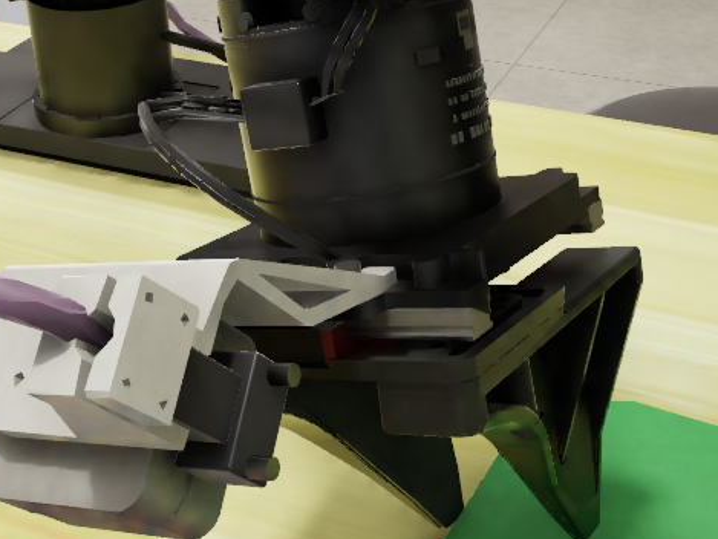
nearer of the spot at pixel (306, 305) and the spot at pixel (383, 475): spot at pixel (306, 305)
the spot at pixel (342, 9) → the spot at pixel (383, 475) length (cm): 13.4
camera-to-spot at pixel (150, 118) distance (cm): 25.7
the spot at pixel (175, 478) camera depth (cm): 22.2
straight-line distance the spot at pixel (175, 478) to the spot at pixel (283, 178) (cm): 8.1
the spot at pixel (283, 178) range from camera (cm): 27.8
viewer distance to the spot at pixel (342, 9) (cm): 26.3
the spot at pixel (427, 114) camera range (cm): 27.1
